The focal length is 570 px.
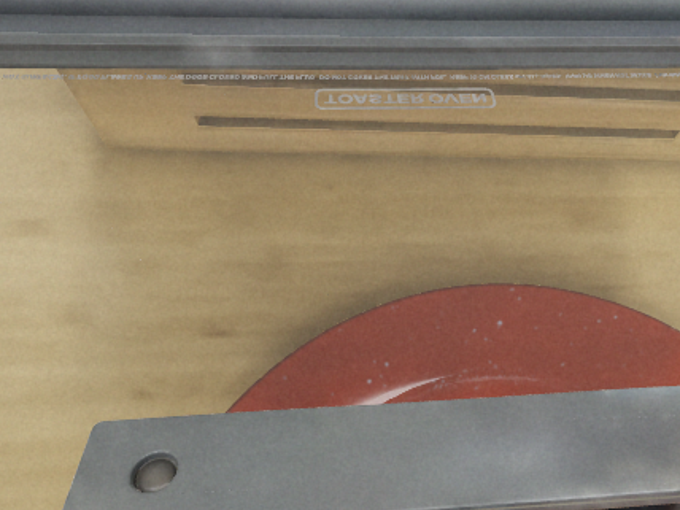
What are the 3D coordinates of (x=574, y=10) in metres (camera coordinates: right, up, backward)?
(0.086, 0.089, -0.203)

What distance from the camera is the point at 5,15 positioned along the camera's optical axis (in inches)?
8.36

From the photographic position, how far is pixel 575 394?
10.7cm

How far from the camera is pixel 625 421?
102mm

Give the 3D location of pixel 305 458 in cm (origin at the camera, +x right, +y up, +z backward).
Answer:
(-0.6, -3.6, -10.1)

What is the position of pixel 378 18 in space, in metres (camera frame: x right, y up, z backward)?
(0.015, 0.085, -0.209)

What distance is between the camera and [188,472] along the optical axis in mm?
100

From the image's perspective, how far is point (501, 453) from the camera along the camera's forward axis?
0.099 metres

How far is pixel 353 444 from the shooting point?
0.103m

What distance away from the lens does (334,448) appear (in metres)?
0.102

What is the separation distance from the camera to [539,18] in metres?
0.207

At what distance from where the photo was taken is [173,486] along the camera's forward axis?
0.099m
